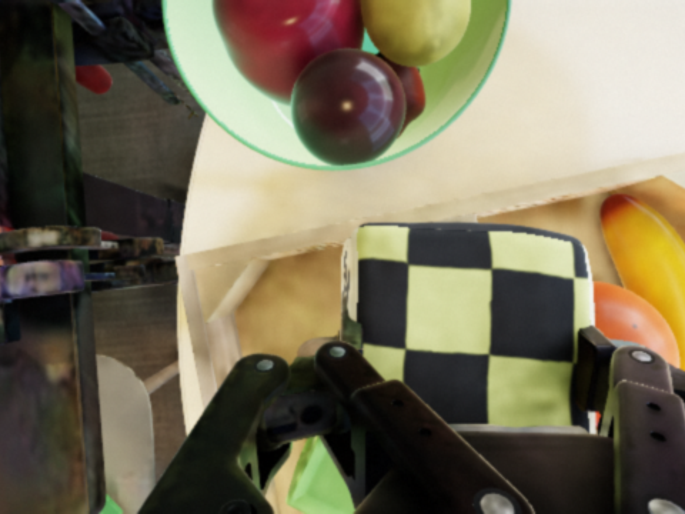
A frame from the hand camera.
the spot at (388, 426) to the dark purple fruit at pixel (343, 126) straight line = 0.142 metres.
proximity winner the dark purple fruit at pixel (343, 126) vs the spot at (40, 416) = The dark purple fruit at pixel (343, 126).
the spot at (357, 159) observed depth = 0.208 metres.
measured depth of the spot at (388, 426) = 0.085 metres.
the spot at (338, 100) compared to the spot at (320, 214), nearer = The spot at (338, 100).
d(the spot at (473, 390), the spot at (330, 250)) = 0.151 metres.
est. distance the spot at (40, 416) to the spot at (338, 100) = 0.310 metres.
